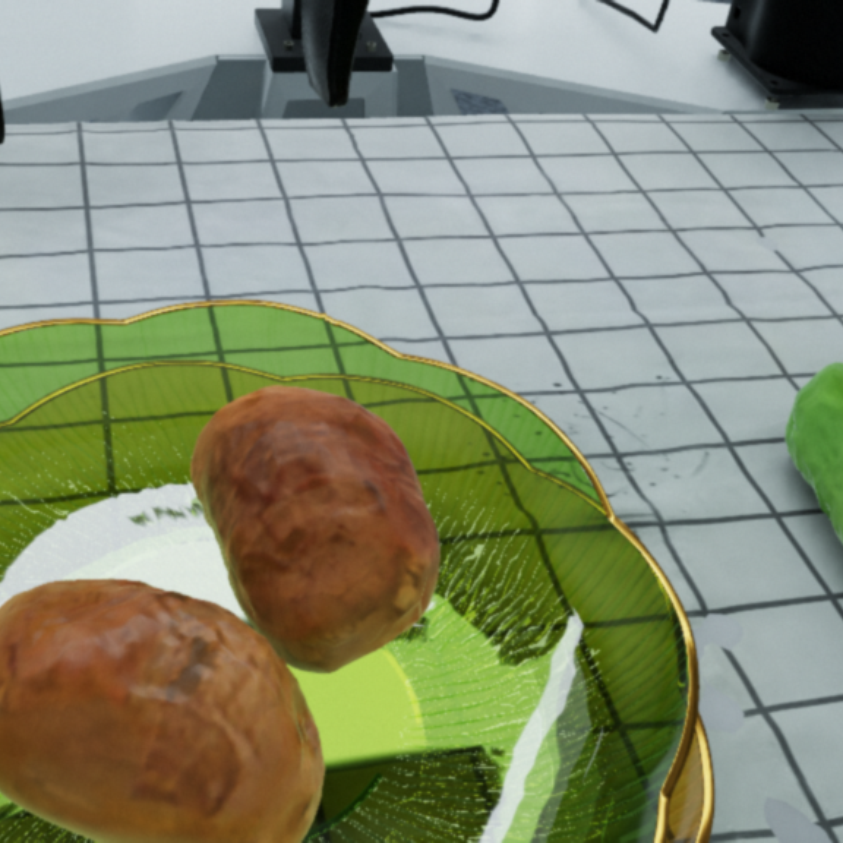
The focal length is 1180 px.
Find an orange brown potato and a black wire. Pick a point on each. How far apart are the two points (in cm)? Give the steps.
Orange brown potato: pixel (287, 507), depth ≈ 31.0 cm
Black wire: pixel (476, 15), depth ≈ 75.8 cm
Gap across the image ≈ 29.8 cm
Depth gap = 75.8 - 31.0 = 44.8 cm
Distance = √(gap across the image² + depth gap²) = √(29.8² + 44.8²) = 53.8 cm
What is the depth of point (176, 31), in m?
0.73
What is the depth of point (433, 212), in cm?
57.8
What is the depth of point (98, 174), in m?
0.57
